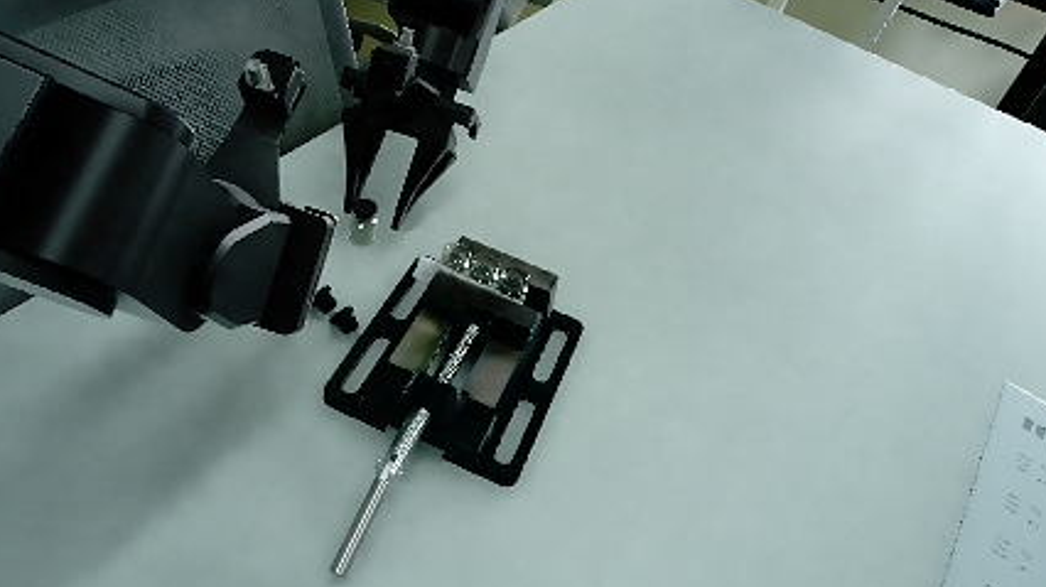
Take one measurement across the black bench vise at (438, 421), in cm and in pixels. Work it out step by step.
Real size ≈ 13.7 cm
Edges: (331, 374), (527, 460)
Apparent size = sqrt((527 - 331)^2 + (460 - 374)^2) = 214 px
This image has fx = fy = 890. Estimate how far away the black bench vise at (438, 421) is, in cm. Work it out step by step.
Distance from the camera = focal length * real size / apparent size = 890 * 13.7 / 214 = 57.0 cm
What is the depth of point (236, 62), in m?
0.72
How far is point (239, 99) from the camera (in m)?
0.73
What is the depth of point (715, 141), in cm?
87.9
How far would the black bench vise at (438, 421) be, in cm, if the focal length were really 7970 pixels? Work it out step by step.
Distance from the camera = focal length * real size / apparent size = 7970 * 13.7 / 214 = 510.2 cm
